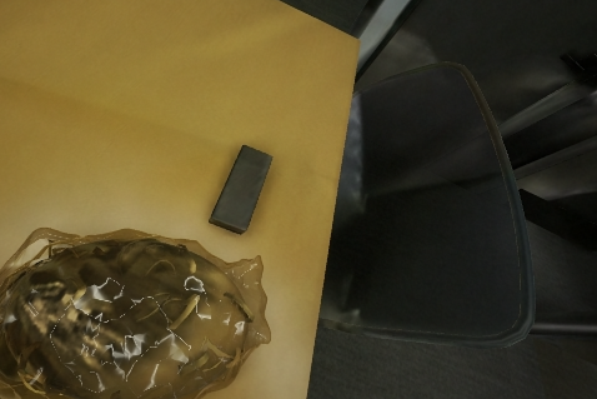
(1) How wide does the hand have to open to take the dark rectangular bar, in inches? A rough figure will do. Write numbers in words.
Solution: Two inches.
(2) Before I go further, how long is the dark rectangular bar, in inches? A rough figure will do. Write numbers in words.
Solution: Five inches.
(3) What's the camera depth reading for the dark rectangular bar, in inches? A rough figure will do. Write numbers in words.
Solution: Fourteen inches.
